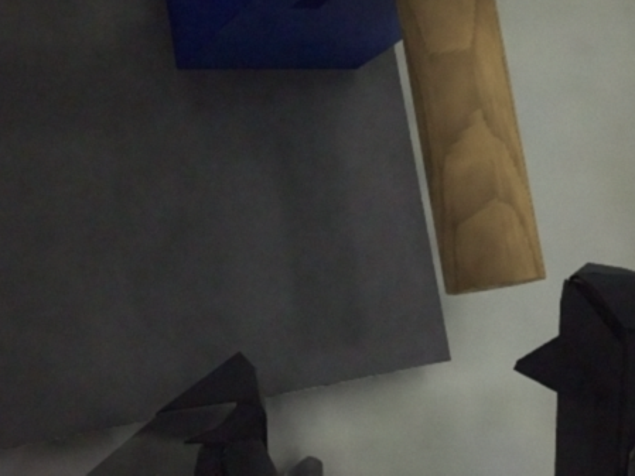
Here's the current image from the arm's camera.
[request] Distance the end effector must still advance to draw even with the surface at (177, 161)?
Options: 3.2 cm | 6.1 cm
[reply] 6.1 cm
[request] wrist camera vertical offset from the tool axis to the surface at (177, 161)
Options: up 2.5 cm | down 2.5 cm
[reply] up 2.5 cm
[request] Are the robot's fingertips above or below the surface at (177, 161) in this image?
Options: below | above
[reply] below
